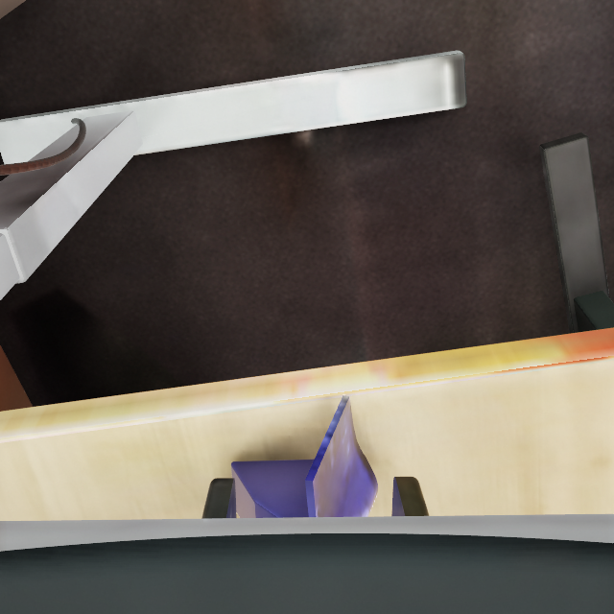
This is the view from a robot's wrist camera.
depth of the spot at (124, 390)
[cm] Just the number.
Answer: 136.7
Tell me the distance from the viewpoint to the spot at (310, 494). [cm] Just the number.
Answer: 19.5
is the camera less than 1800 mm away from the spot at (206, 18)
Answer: yes
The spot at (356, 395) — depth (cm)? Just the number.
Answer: 24.1
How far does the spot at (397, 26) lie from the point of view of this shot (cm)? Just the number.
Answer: 107.3
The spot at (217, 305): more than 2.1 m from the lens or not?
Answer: no
